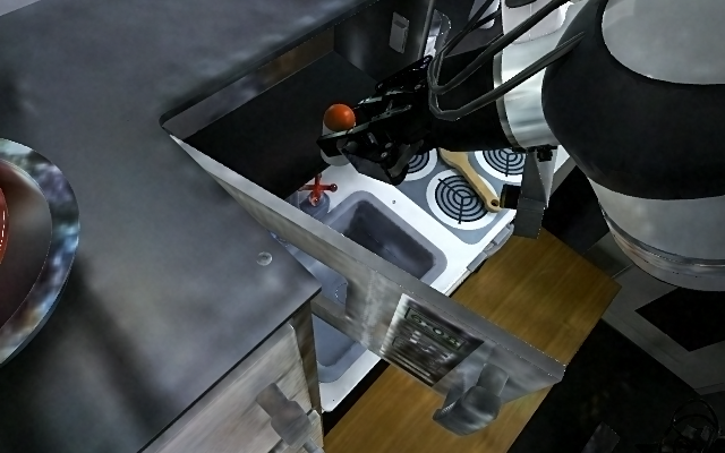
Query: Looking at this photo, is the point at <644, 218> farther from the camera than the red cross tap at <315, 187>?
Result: No.
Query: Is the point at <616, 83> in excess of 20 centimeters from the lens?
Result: No.
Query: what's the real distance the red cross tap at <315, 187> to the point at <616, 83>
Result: Approx. 49.6 centimeters.
